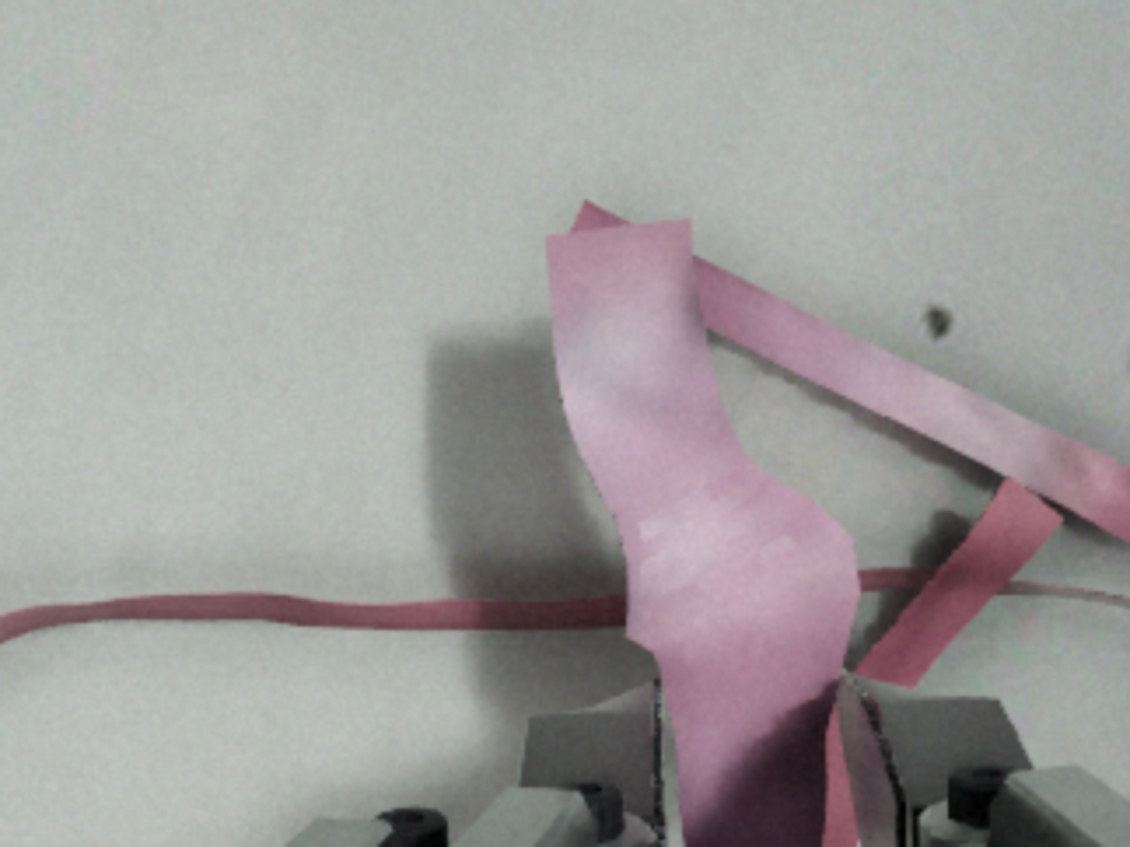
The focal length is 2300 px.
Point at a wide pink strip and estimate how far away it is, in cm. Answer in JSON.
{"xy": [771, 656], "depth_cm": 22.8}
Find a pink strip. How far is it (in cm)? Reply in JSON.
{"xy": [292, 610], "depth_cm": 27.3}
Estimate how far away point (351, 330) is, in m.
0.271
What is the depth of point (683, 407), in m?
0.230
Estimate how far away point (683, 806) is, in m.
0.228
